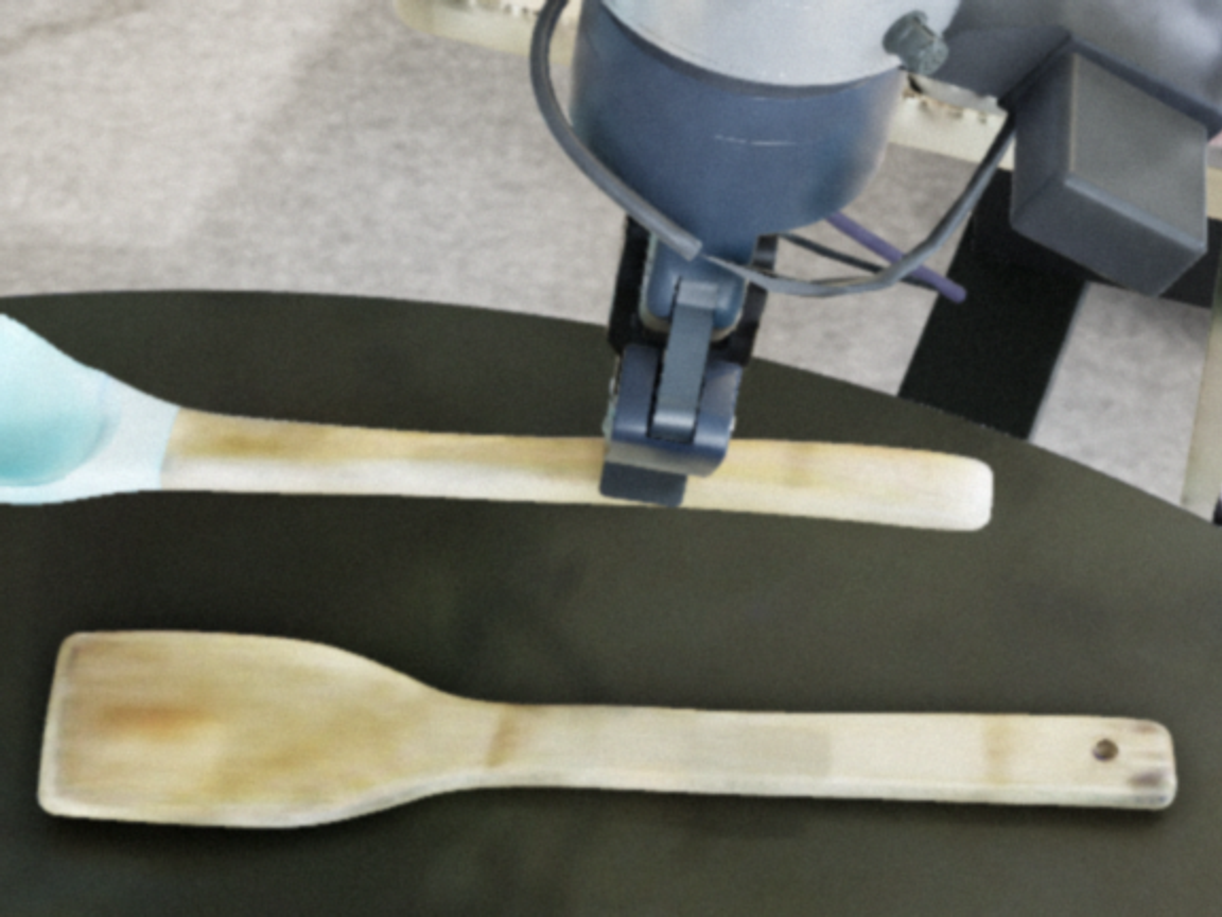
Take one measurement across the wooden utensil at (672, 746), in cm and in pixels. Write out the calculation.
Actual size ≈ 29.6 cm
Edges: (46, 722), (1175, 767)
Size in pixels = √((1175 − 46)² + (767 − 722)²) = 1130 px
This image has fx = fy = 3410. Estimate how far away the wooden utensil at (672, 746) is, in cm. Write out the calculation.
Distance from the camera = focal length × actual size / size in pixels = 3410 × 29.6 / 1130 = 89.3 cm
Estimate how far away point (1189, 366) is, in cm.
207.1
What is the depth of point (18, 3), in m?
2.266
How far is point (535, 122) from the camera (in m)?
2.203
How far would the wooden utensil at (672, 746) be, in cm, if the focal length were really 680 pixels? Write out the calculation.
Distance from the camera = focal length × actual size / size in pixels = 680 × 29.6 / 1130 = 17.8 cm
